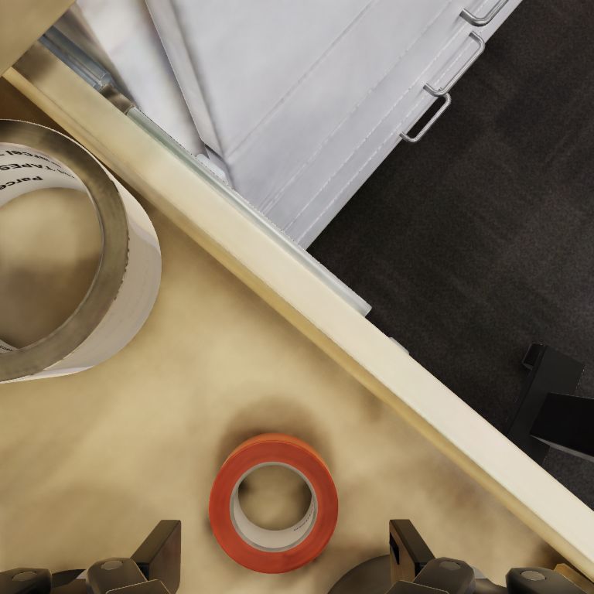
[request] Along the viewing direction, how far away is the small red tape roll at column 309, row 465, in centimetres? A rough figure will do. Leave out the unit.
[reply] 20
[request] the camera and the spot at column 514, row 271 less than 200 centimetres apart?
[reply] Yes.
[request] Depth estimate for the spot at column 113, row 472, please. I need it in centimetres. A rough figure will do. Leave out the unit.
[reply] 22
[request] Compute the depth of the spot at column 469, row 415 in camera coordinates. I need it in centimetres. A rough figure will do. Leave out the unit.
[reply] 14
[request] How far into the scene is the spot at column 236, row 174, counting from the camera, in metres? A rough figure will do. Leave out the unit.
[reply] 0.29
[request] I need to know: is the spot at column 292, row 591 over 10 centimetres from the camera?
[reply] Yes.
